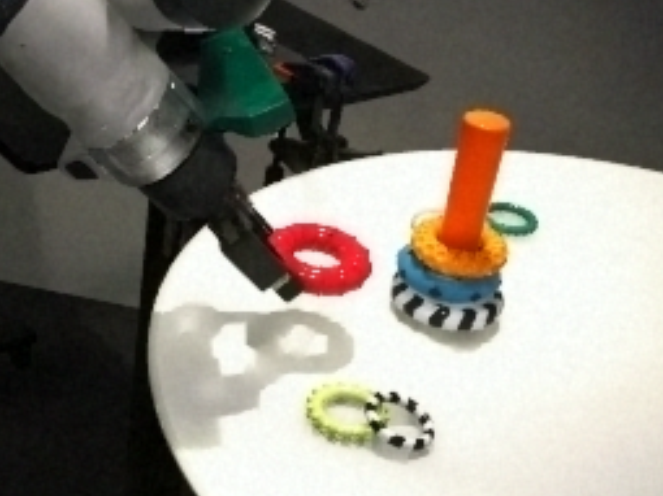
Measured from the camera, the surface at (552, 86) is 262.6 cm away.
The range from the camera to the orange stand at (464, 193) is 108.4 cm.
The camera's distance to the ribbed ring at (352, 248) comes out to 106.2 cm.
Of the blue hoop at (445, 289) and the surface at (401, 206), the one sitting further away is the surface at (401, 206).
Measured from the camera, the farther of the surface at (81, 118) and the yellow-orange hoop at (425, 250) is the yellow-orange hoop at (425, 250).
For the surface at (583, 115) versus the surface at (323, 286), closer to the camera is the surface at (323, 286).
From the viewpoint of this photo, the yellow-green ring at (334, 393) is 100.0 cm away.
